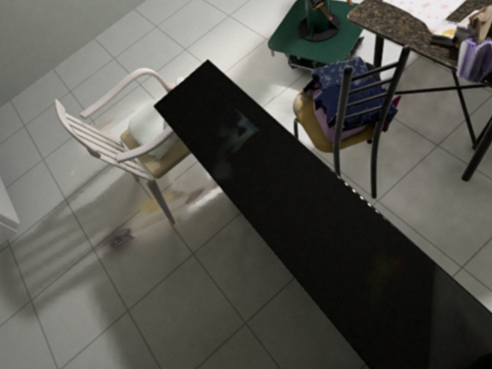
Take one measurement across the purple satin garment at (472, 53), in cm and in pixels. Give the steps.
Actual size ≈ 13.4 cm
Edges: (461, 42), (490, 71)
Size in the image = √((490 − 461)² + (71 − 42)²) = 41 px
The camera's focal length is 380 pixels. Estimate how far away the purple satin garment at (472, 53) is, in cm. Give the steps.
Distance from the camera = focal length × actual size / size in the image = 380 × 13.4 / 41 = 124.2 cm
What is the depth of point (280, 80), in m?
2.532
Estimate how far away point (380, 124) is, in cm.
146.1
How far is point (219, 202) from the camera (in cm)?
219.2
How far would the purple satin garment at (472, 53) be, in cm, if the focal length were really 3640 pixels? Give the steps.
Distance from the camera = focal length × actual size / size in the image = 3640 × 13.4 / 41 = 1189.7 cm
